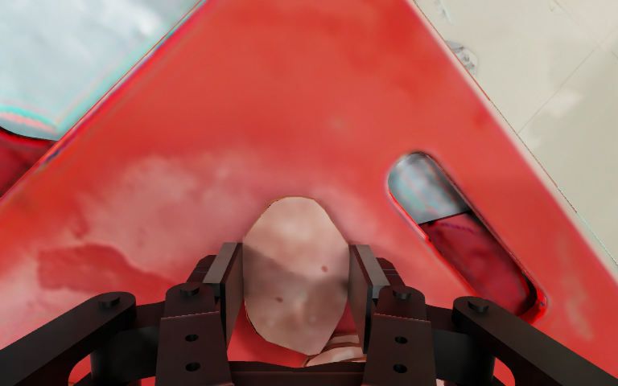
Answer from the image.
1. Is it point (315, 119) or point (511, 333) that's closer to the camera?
Point (511, 333).
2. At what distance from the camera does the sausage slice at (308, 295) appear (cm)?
Approximately 15.5 cm.
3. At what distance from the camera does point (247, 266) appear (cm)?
Approximately 15.1 cm.
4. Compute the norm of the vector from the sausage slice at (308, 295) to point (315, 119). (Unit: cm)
Approximately 6.5 cm.
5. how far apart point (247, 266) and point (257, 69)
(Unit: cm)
Approximately 7.0 cm.
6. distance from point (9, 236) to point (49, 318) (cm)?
Approximately 3.6 cm.
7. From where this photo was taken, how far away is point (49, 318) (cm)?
Approximately 16.2 cm.
